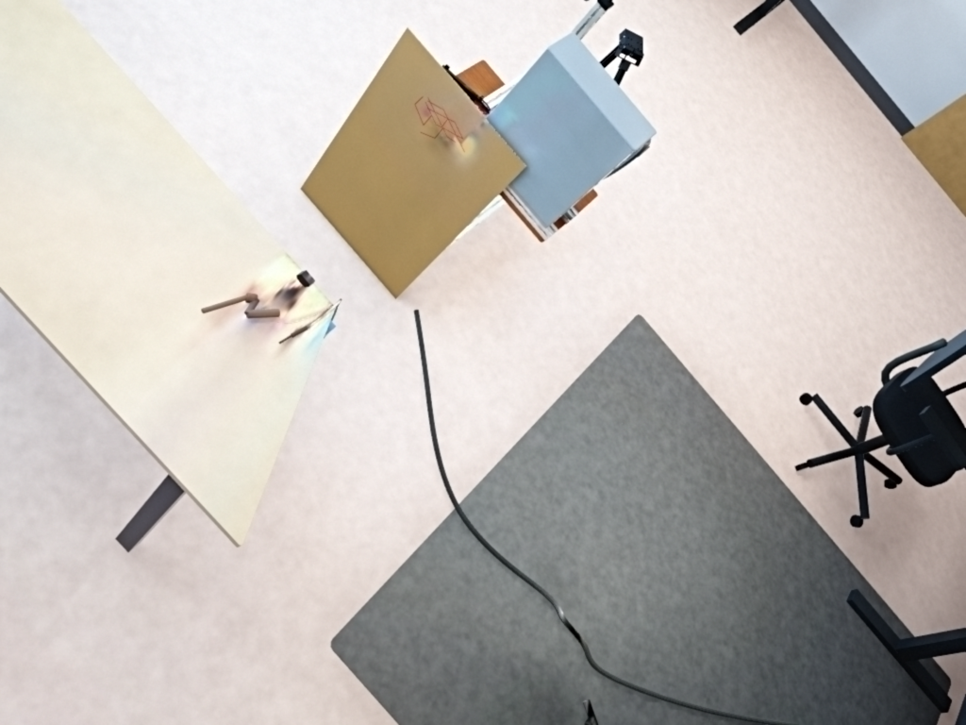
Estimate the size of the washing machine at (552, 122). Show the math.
Real size ≈ 36.6 cm
Edge pixels: (517, 81), (601, 181)
Apparent size = √((601 − 517)² + (181 − 81)²) = 131 px
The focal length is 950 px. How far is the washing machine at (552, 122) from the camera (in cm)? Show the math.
Depth = focal length × real size ÷ apparent size = 950 × 36.6 ÷ 131 = 265.4 cm
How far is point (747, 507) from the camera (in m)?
3.982
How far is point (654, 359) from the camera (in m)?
4.043
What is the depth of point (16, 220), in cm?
214.3
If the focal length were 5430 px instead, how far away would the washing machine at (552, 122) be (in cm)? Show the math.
Depth = focal length × real size ÷ apparent size = 5430 × 36.6 ÷ 131 = 1517.1 cm
